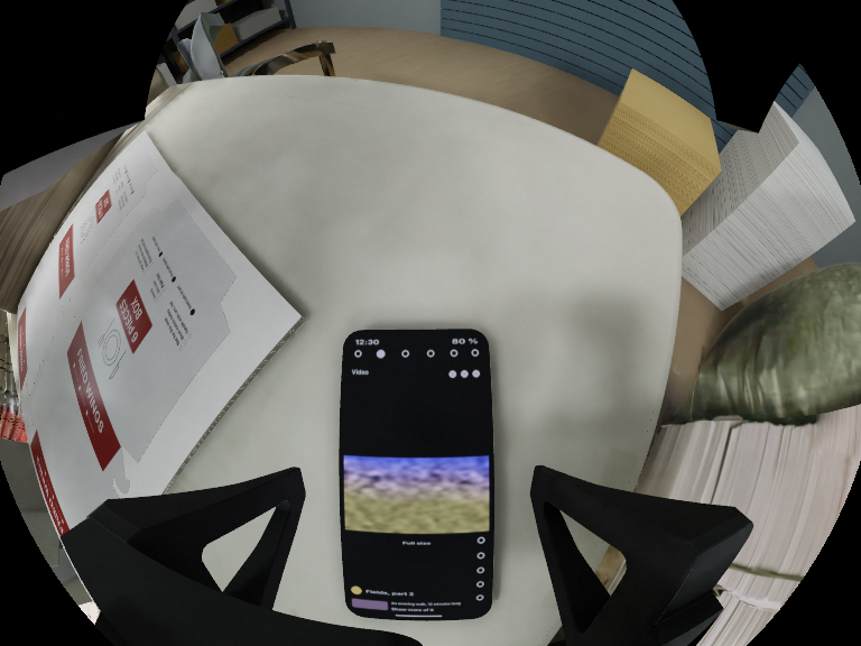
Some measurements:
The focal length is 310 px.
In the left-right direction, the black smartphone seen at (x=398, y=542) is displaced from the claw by one centimetre left.
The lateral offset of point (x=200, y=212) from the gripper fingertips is nineteen centimetres left.
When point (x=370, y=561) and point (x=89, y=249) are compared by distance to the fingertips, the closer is point (x=370, y=561).
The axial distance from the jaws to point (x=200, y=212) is twelve centimetres.
